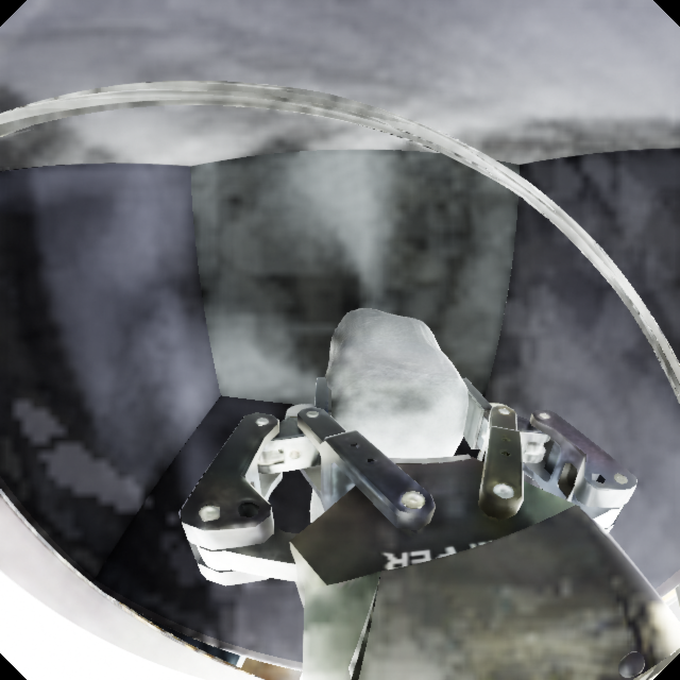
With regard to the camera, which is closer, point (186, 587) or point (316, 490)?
point (316, 490)

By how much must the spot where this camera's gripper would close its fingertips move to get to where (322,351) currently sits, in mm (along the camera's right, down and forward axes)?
(-49, -14, 210)

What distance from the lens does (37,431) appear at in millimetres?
143

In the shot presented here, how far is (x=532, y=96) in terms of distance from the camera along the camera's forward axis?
86mm

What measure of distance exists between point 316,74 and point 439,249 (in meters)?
0.245

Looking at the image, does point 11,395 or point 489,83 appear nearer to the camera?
point 489,83

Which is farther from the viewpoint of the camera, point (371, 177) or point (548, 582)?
point (371, 177)

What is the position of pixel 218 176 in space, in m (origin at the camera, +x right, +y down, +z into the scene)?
(-0.136, -0.182, 0.307)

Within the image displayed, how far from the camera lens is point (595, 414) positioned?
0.154 metres

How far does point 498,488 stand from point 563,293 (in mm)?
201

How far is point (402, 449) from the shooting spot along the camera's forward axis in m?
0.137

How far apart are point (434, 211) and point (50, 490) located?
41.7 cm

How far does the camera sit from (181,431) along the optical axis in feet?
1.093

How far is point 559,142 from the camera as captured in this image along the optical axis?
14.1 centimetres

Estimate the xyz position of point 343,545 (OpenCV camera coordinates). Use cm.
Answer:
(0.1, 4.7, 6.3)

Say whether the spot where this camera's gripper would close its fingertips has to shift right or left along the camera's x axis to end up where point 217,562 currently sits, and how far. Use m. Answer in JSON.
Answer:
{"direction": "left", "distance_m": 0.059}

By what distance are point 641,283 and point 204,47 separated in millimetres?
218

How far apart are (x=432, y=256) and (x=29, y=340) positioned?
0.361 metres

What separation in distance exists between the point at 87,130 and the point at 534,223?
0.340 m

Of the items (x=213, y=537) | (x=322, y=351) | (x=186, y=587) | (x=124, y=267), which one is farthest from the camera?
(x=322, y=351)

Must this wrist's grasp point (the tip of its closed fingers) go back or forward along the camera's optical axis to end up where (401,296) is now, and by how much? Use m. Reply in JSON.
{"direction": "forward", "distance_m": 0.169}

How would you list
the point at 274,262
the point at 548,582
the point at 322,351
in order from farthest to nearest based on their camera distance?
the point at 322,351
the point at 274,262
the point at 548,582

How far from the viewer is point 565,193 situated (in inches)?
7.25

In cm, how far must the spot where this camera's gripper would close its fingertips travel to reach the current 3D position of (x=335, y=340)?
5.4

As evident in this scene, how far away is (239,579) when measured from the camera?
68mm

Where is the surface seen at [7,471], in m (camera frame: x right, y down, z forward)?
(-0.214, 0.085, 0.111)

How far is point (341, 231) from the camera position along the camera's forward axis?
318 mm
